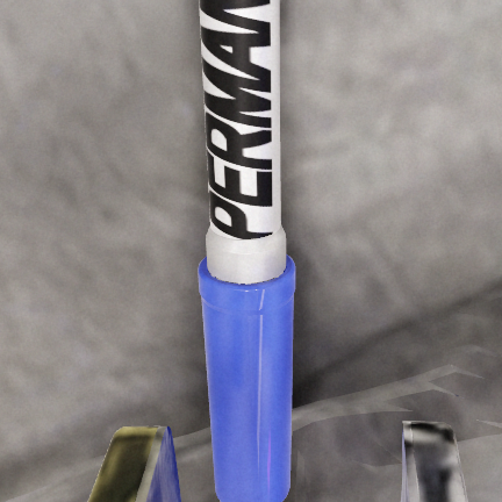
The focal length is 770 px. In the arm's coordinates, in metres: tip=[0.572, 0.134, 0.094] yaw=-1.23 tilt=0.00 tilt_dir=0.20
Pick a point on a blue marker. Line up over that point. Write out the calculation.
Blue marker: pixel (253, 80)
Spot straight below the gripper: (298, 339)
Error right in the picture ≈ -0.005 m
Error up in the picture ≈ 0.053 m
Picture right, in the arm's axes = (cos(yaw), sin(yaw)) = (cos(-1.23), sin(-1.23)) = (0.334, -0.942)
Picture up, in the arm's axes = (-sin(yaw), cos(yaw)) = (0.942, 0.334)
Move = error right · picture right + error up · picture up = -0.005 · (0.334, -0.942) + 0.053 · (0.942, 0.334) = (0.048, 0.022) m
Goal = tip + move = (0.572, 0.134) + (0.048, 0.022) = (0.620, 0.156) m
Length of the move = √(0.048² + 0.022²) = 0.053 m
Lined up to begin with (within 0.02 m)? 0.053 ≥ 0.02, so no
